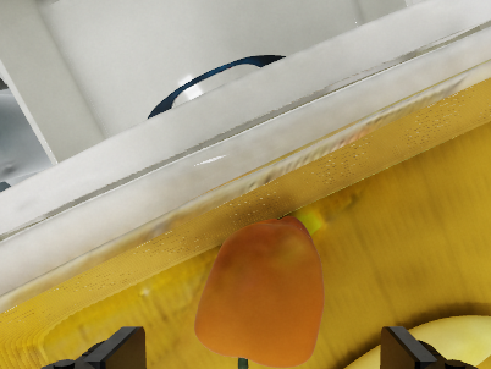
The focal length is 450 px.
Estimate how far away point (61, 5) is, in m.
0.518
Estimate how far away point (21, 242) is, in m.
0.277
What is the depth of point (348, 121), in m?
0.257
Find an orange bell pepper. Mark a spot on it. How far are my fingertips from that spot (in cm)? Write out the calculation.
Where the fingertips would meet: at (263, 349), depth ≈ 16.3 cm
Orange bell pepper: at (266, 323), depth ≈ 21.6 cm
Ahead = object depth − fingertip depth = 21.6 − 16.3 = 5.3 cm
Right of the fingertips ≈ 0.1 cm
Down from the fingertips ≈ 0.0 cm
Straight-line distance = √(ahead² + right² + down²) = √(5.3² + 0.1² + 0.0²) = 5.3 cm
